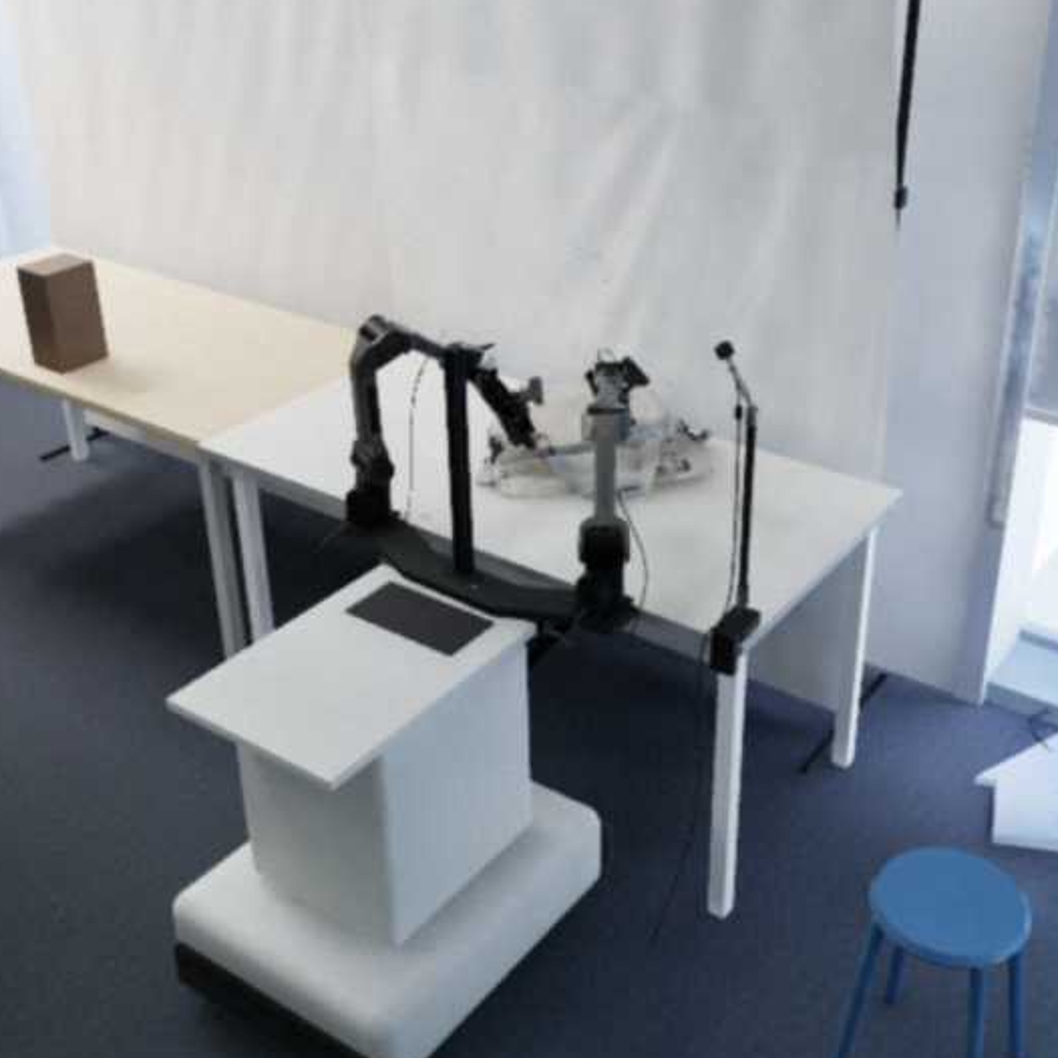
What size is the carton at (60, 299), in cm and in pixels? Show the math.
True size: about 30.4 cm
Edges: (52, 255), (74, 369)
Apparent size = sqrt((74 - 52)^2 + (369 - 255)^2) = 116 px
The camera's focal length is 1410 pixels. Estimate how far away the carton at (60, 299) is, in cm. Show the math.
Distance from the camera = focal length * true size / apparent size = 1410 * 30.4 / 116 = 369.5 cm
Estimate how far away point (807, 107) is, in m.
3.002
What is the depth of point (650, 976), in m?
2.868
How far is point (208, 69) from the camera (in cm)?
402.2
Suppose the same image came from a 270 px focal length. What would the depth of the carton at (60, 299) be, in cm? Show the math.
Distance from the camera = focal length * true size / apparent size = 270 * 30.4 / 116 = 70.8 cm
